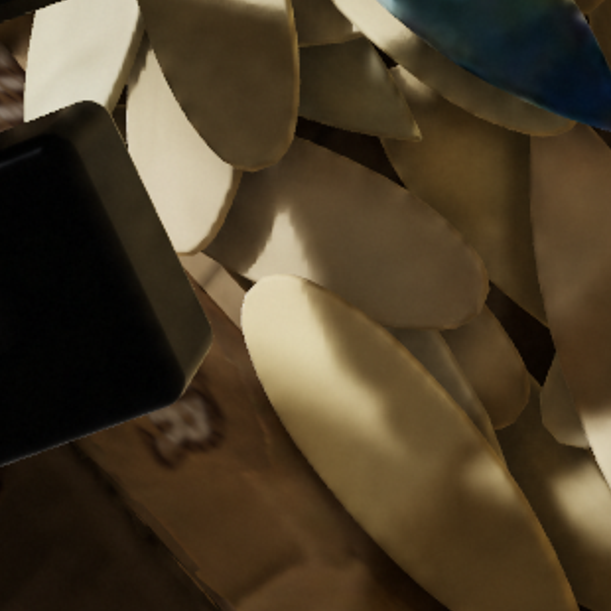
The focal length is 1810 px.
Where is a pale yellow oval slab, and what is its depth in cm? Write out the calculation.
Position in the image: (414, 454)
Edge pixels: (349, 512), (468, 416)
Size in pixels = sqrt((468 - 349)^2 + (512 - 416)^2) = 153 px
Real size ≈ 3.3 cm
Depth = focal length * real size / size in pixels = 1810 * 3.3 / 153 = 39.0 cm
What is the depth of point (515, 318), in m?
0.39
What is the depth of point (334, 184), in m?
0.39
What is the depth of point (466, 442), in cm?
36.8
